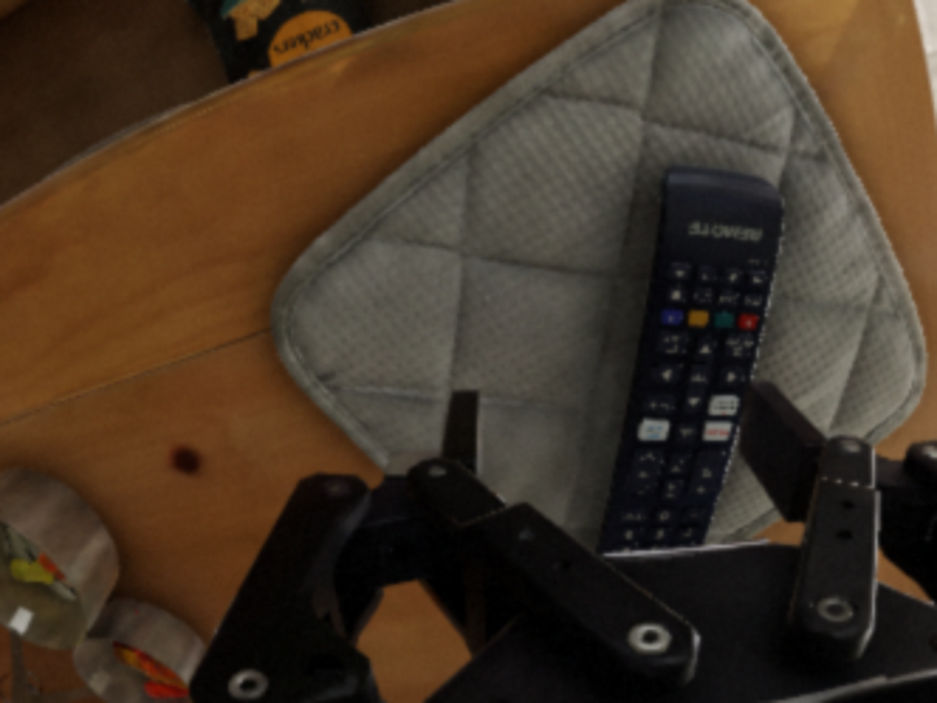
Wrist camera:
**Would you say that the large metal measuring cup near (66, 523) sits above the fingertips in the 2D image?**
No.

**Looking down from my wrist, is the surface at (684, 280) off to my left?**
No

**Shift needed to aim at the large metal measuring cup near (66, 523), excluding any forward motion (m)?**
Slide 0.224 meters left and 0.082 meters down.

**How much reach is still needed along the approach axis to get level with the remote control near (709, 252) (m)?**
0.033 meters from the fingertips.

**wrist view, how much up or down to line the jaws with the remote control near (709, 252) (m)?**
You need 0.037 meters up.

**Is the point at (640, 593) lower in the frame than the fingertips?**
Yes.

